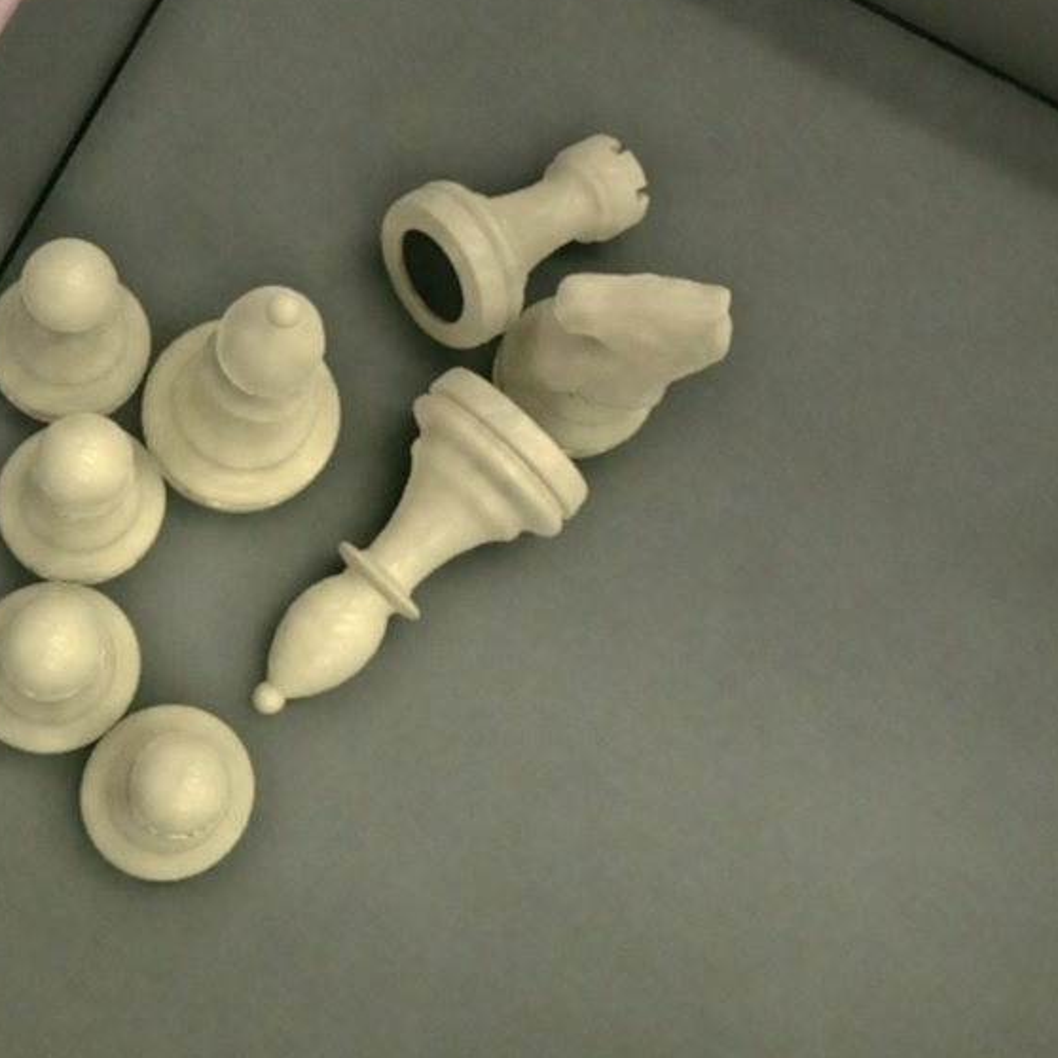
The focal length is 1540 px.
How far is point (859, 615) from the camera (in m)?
0.175
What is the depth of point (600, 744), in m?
0.163
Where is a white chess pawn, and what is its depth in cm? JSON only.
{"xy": [54, 638], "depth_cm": 12.7}
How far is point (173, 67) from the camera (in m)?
0.172
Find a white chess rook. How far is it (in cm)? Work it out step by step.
Position in the image: (448, 273)
Edges: (397, 291), (640, 170)
Span in pixels = sqrt((640 - 397)^2 + (291 - 170)^2) = 271 px
Physical span: about 3.0 cm
Depth = focal length * physical span / span in pixels = 1540 * 3.0 / 271 = 17.0 cm
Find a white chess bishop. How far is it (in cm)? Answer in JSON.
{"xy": [247, 419], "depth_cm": 14.1}
